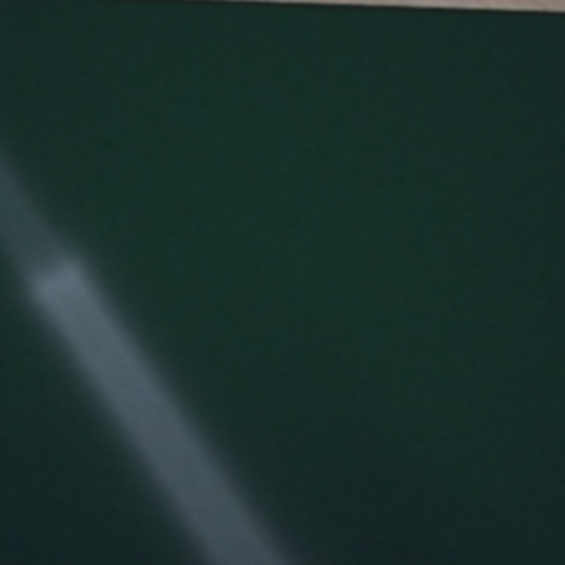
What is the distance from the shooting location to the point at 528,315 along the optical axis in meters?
0.061

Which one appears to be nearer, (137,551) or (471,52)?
(137,551)

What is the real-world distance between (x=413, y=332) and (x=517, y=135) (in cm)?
1.9

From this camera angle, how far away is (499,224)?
0.214 feet

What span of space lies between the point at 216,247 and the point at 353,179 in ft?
0.038

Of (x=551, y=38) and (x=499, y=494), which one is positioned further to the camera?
(x=551, y=38)

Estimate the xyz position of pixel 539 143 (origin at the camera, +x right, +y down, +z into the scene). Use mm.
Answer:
(19, -10, 69)

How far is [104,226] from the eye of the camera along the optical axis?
63 mm

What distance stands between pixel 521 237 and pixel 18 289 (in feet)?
0.114

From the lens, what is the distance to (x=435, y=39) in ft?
0.245

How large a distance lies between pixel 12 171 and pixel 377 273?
0.089 ft

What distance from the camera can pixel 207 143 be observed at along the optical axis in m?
0.068

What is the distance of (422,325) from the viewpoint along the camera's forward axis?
0.060 metres

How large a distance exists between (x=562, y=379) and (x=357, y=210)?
0.018m

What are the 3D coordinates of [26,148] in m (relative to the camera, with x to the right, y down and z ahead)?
(-0.019, -0.010, 0.067)

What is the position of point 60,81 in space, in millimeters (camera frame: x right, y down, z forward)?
(-17, -15, 70)

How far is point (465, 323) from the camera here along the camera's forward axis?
0.061 metres

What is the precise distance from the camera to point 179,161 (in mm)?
67

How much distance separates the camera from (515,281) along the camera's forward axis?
0.063 meters
